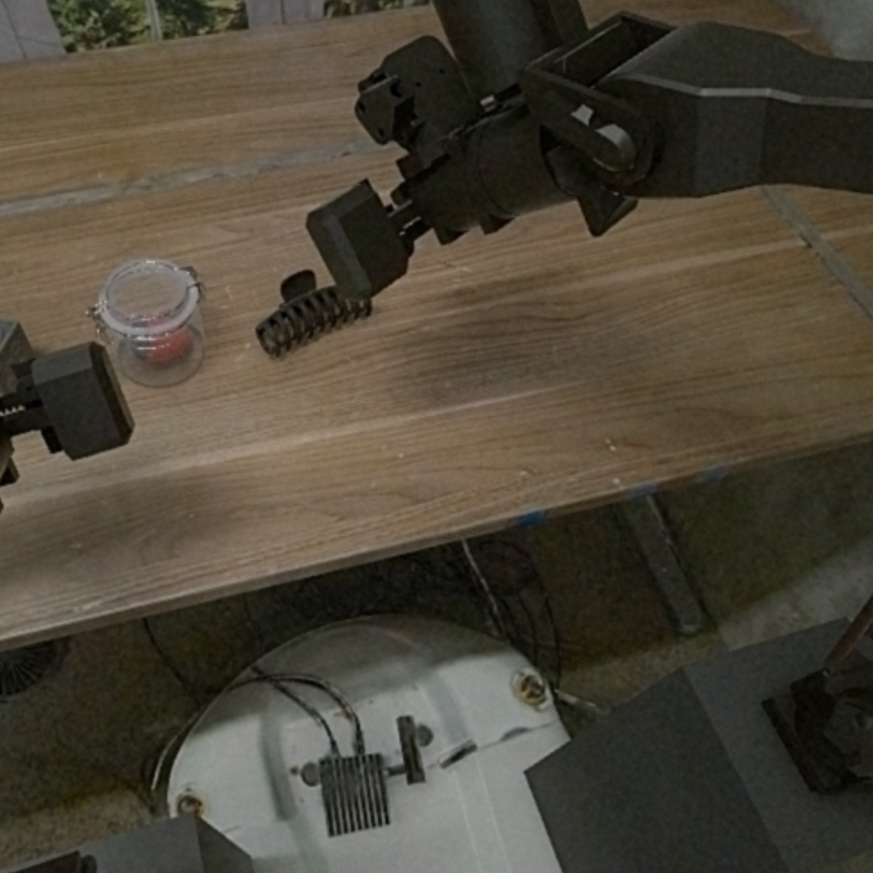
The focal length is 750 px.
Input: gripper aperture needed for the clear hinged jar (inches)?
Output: About 3.5 inches
